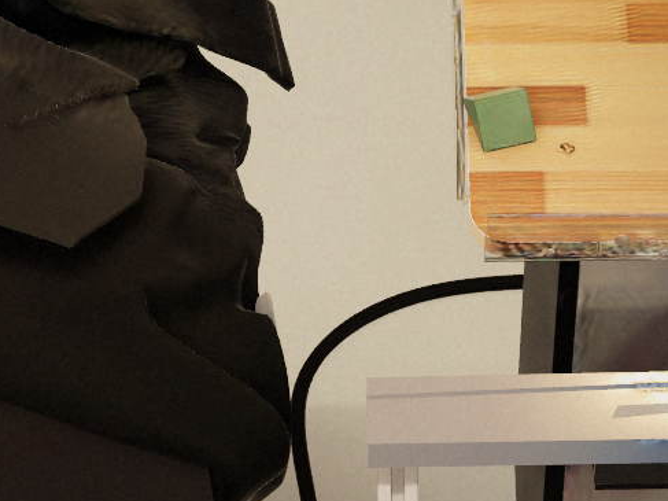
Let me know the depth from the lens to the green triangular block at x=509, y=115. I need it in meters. Approx. 1.57 m
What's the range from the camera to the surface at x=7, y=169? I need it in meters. Approx. 1.55 m
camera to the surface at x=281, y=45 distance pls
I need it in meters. Approx. 1.62 m
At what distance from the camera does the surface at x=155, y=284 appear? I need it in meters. Approx. 1.52 m
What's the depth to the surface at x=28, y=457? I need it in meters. Approx. 1.51 m
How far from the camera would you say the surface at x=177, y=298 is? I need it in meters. Approx. 1.52 m
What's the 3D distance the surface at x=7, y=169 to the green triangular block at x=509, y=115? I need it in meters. Approx. 0.26 m
